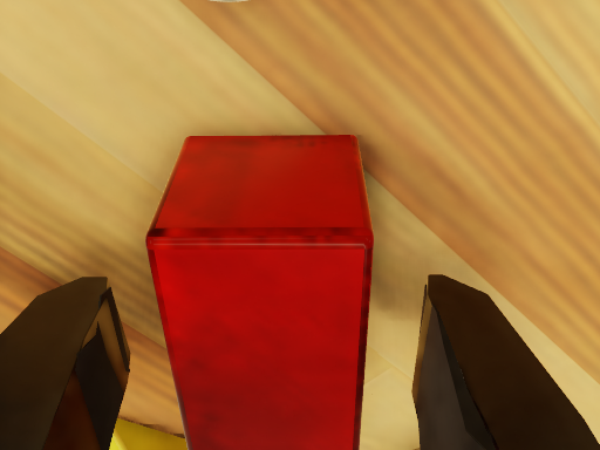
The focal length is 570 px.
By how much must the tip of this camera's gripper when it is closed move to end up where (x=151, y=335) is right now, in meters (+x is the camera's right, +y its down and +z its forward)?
(-0.025, 0.007, 0.019)

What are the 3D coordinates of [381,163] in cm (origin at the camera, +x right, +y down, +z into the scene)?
(1.4, -1.1, 9.8)

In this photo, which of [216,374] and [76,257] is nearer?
[216,374]

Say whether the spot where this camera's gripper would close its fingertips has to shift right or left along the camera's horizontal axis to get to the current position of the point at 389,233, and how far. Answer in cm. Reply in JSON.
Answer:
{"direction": "right", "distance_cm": 2.3}

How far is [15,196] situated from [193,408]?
5.0cm

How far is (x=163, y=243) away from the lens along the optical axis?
2.83 inches

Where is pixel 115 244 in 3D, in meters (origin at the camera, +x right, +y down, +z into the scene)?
(-0.035, 0.004, 0.108)

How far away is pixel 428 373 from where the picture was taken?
0.303 feet

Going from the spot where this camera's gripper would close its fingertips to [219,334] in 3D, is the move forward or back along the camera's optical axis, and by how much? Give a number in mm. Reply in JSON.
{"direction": "back", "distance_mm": 22}

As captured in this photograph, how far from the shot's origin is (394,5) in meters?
0.083

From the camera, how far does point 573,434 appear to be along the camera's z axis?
0.068m

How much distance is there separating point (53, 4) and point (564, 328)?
112 millimetres

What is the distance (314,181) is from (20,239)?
6.1cm

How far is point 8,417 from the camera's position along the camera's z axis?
0.072m

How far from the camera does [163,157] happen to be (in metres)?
0.098

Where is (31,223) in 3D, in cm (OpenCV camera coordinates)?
(-5.0, 0.0, 10.6)

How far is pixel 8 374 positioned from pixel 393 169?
2.62 inches

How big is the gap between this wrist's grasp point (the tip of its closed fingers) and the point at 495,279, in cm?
4.6

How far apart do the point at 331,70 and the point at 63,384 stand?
0.059m

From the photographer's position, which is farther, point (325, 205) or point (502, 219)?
point (502, 219)

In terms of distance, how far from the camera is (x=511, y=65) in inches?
3.47

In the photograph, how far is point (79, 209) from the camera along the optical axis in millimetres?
104

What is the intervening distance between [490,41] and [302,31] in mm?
28

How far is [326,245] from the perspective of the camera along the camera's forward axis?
0.072 metres
